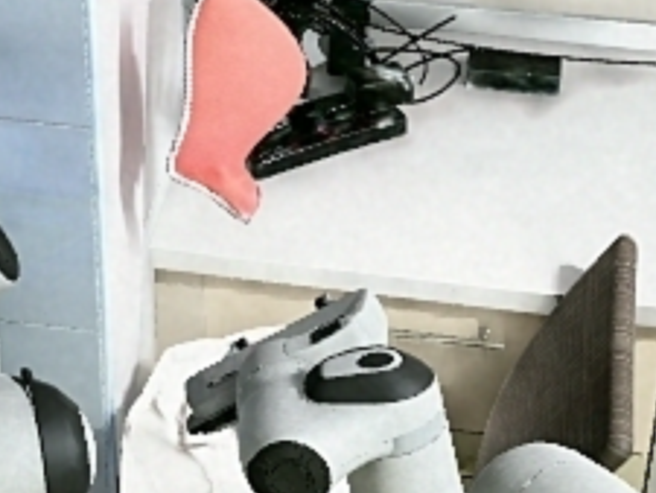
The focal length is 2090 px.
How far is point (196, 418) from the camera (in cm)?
192.9
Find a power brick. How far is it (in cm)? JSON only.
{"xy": [526, 74], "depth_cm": 291.0}
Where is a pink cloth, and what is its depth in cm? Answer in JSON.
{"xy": [252, 97], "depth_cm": 230.7}
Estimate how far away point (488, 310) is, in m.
2.646
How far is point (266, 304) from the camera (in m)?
2.720
